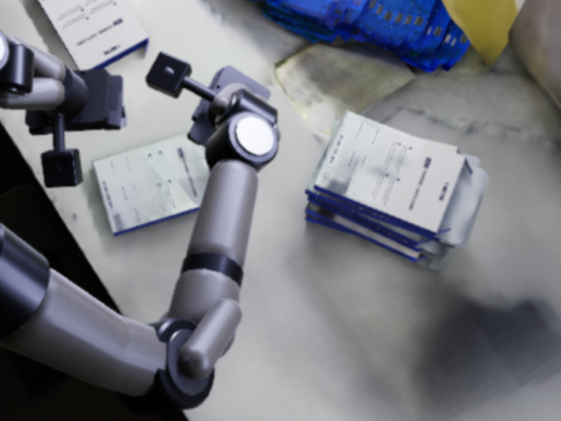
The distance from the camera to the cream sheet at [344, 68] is 1.8 metres.
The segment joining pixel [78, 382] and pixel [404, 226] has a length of 0.8 metres.
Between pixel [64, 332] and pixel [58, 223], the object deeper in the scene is pixel [58, 223].
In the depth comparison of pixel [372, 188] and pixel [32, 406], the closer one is pixel [372, 188].
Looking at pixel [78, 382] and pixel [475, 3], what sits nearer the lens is pixel [475, 3].
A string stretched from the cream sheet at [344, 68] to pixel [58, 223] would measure 0.7 metres.
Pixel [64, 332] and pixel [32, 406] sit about 1.1 metres from each other.
